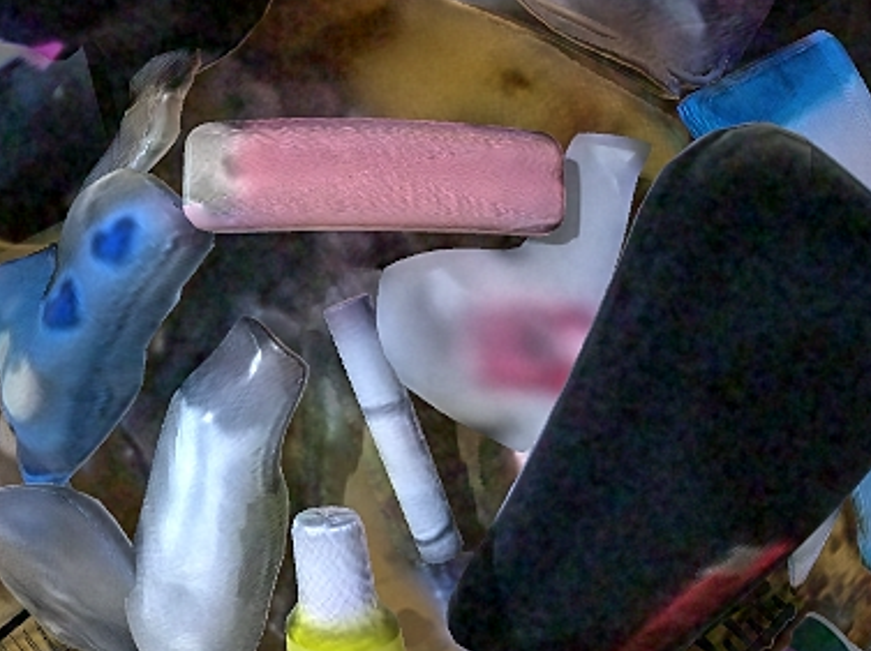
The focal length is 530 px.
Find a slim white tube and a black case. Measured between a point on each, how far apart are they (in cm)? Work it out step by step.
Slim white tube: at (373, 365), depth ≈ 13.7 cm
Black case: at (719, 308), depth ≈ 6.1 cm
Gap in the image plane ≈ 4.8 cm
Depth gap = 13.7 − 6.1 = 7.6 cm
Total distance = √(gap in the image plane² + depth gap²) = √(4.8² + 7.6²) = 9.0 cm
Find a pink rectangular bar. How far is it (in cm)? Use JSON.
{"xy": [447, 174], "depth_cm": 11.5}
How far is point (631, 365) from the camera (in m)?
0.072
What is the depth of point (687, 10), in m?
0.100
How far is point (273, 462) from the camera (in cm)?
13.9
